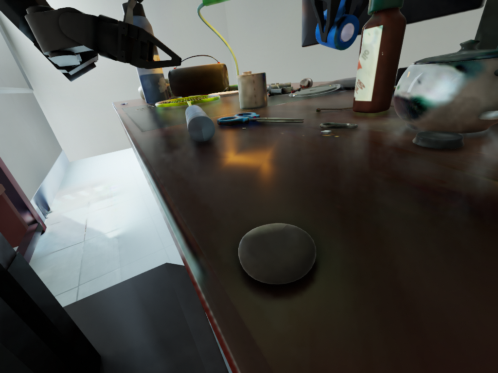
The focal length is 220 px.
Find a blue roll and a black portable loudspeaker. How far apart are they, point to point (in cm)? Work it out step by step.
Blue roll: at (339, 37), depth ≈ 37.4 cm
Black portable loudspeaker: at (196, 84), depth ≈ 95.0 cm
Difference in the image plane ≈ 42.8 cm
Depth difference = 95.0 − 37.4 = 57.6 cm
Straight-line distance = √(difference in the image plane² + depth difference²) = √(42.8² + 57.6²) = 71.8 cm
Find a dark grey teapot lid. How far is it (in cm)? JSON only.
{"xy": [467, 47], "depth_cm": 17.6}
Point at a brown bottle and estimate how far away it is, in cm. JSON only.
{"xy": [378, 66], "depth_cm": 26.1}
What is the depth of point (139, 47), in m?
0.412
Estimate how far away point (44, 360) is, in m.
0.354
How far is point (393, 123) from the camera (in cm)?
23.6
